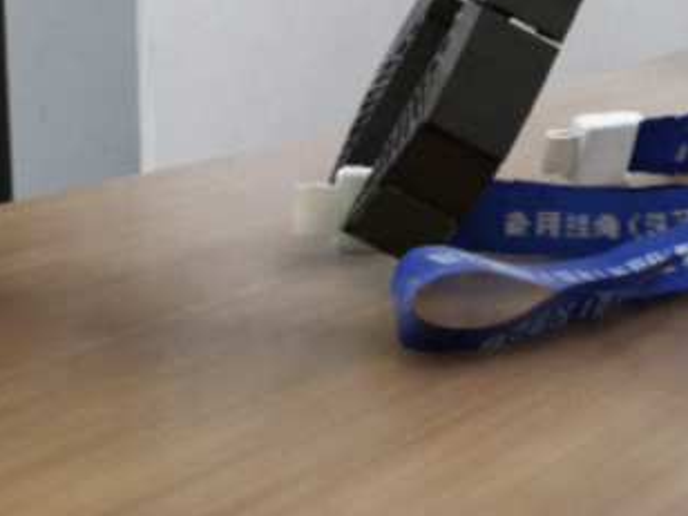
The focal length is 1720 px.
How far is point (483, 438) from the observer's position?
35.3 centimetres

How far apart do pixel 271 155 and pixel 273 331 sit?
0.877ft

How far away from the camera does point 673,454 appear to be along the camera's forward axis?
0.34m

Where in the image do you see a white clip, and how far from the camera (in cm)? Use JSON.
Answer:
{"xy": [606, 139], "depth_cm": 61.3}

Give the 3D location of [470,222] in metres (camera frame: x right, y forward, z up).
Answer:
(0.038, 0.515, 0.011)

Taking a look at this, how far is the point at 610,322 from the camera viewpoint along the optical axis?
0.44 meters

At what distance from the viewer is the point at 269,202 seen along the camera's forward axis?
600 mm

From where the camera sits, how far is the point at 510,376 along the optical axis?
39.6 cm

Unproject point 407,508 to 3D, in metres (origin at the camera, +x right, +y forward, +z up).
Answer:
(0.012, 0.316, -0.046)

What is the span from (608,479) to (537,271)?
12.1 cm

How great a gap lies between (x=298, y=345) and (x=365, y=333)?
0.02 metres

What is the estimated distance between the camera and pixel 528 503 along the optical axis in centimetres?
31.7

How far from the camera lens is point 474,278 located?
489mm

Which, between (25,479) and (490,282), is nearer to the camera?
(25,479)

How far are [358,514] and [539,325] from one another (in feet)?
0.42

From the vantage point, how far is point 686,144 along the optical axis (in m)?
0.64

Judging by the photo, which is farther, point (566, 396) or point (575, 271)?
point (575, 271)

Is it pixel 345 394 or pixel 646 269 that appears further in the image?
pixel 646 269
